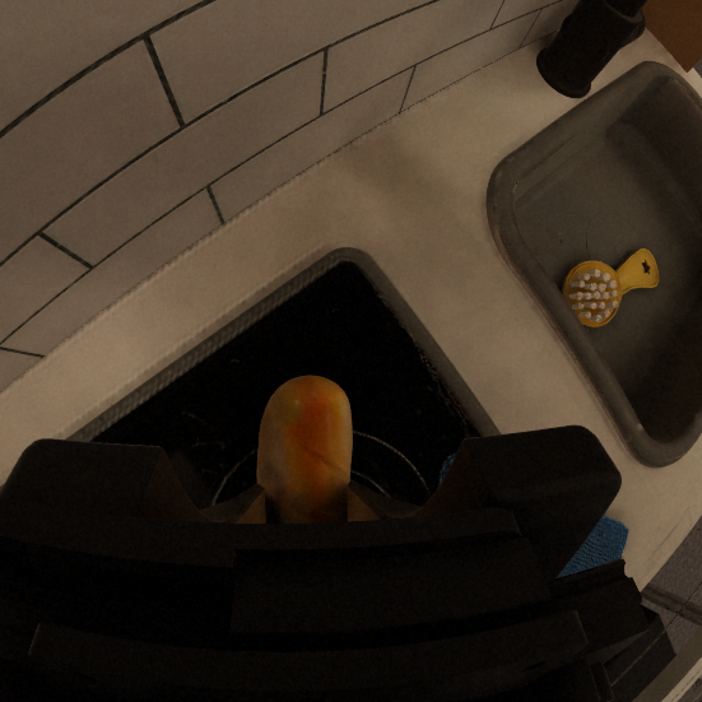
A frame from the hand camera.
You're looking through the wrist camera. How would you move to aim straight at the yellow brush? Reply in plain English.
The in-plane displacement between the gripper axis and the yellow brush amounts to 7.0 inches to the right and 1.5 inches up.
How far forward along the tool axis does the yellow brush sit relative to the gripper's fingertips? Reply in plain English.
The approach-axis offset between the TCP and the yellow brush is 3.8 inches.
